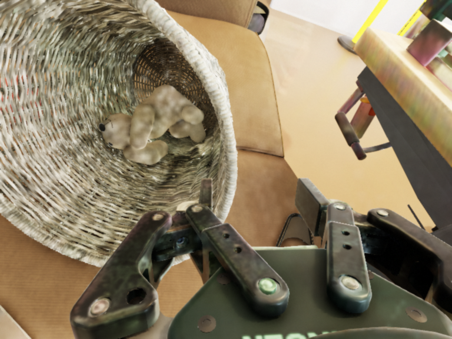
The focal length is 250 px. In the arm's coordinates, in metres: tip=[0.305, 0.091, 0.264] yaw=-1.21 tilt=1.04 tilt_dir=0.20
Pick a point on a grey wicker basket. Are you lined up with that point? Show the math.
Grey wicker basket: pixel (85, 19)
Spot straight below the gripper: (194, 268)
Offset right in the picture ≈ -0.163 m
Offset up in the picture ≈ 0.196 m
Picture right, in the arm's axes = (cos(yaw), sin(yaw)) = (cos(-1.21), sin(-1.21)) = (0.353, -0.936)
Picture up, in the arm's axes = (-sin(yaw), cos(yaw)) = (0.936, 0.353)
Move = offset right × picture right + offset up × picture up = -0.163 × (0.353, -0.936) + 0.196 × (0.936, 0.353) = (0.126, 0.222) m
New position = tip + move = (0.305, 0.091) + (0.126, 0.222) = (0.431, 0.313) m
Length of the move = √(0.126² + 0.222²) = 0.255 m
Lined up (within 0.02 m)? 0.255 ≥ 0.02, so no
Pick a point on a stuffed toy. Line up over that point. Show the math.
Stuffed toy: pixel (119, 126)
Spot straight below the gripper: (194, 268)
Offset right in the picture ≈ -0.129 m
Offset up in the picture ≈ 0.177 m
Picture right, in the arm's axes = (cos(yaw), sin(yaw)) = (cos(-1.21), sin(-1.21)) = (0.353, -0.936)
Picture up, in the arm's axes = (-sin(yaw), cos(yaw)) = (0.936, 0.353)
Move = offset right × picture right + offset up × picture up = -0.129 × (0.353, -0.936) + 0.177 × (0.936, 0.353) = (0.120, 0.183) m
New position = tip + move = (0.305, 0.091) + (0.120, 0.183) = (0.425, 0.274) m
Length of the move = √(0.120² + 0.183²) = 0.219 m
Lined up already (within 0.02 m)? 0.219 ≥ 0.02, so no
